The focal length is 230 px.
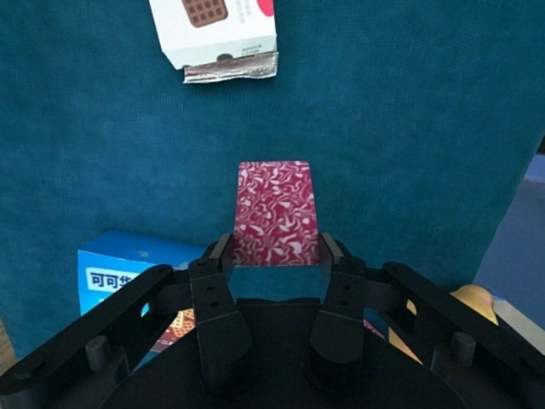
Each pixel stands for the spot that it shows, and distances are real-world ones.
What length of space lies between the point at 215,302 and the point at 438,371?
0.228ft

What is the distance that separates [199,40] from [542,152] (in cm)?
52.8

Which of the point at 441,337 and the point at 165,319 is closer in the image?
the point at 441,337

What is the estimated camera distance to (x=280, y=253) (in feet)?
0.48

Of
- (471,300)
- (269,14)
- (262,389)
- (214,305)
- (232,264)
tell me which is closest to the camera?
(262,389)

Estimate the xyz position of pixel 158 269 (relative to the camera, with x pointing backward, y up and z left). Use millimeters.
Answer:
(-99, -29, 50)

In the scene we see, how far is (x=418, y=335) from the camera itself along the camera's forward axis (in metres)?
0.08

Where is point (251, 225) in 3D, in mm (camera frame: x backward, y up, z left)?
(-157, -14, 14)

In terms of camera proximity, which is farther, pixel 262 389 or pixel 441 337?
pixel 441 337

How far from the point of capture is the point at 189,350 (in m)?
0.06

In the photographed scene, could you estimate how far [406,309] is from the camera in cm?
10.3

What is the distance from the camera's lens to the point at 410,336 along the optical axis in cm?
8.8

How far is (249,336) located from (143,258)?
0.846ft

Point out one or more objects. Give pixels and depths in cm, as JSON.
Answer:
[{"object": "playing card", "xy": [287, 198], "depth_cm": 16.8}]

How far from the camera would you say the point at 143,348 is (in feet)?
0.28

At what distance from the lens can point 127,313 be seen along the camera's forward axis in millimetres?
77

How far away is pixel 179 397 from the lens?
5.0 centimetres

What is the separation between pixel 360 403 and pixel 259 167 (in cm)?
15.7
